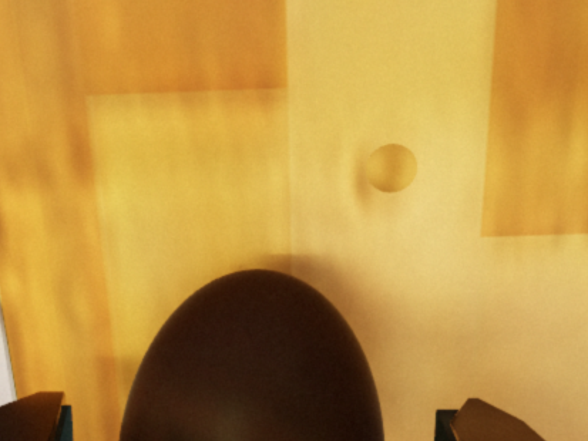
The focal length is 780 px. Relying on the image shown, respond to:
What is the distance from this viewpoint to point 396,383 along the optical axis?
13.7cm

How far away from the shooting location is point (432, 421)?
140 millimetres

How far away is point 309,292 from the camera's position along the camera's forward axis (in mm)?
108

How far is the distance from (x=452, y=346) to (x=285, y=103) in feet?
0.17

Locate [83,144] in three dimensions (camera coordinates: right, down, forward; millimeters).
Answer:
(-33, -12, 118)

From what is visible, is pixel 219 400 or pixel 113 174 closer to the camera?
pixel 219 400

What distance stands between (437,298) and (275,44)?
0.163 feet

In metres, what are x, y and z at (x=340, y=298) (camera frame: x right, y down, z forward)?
(0.008, 0.013, 0.130)

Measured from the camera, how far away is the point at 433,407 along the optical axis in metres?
0.14

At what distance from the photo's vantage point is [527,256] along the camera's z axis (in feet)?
0.42

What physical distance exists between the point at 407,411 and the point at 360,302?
0.02m

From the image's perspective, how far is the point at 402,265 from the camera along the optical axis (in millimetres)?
128

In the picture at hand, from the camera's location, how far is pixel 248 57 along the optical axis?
0.12 m

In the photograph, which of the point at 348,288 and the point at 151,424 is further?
the point at 348,288

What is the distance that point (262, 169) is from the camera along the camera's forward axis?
121 mm

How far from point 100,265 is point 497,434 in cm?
6.5

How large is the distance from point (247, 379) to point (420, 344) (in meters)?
0.05

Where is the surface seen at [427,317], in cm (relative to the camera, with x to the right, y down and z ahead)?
(2.2, 1.6, 13.2)

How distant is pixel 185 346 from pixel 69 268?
0.03 metres

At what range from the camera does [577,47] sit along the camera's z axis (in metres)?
0.12

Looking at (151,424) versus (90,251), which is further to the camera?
(90,251)
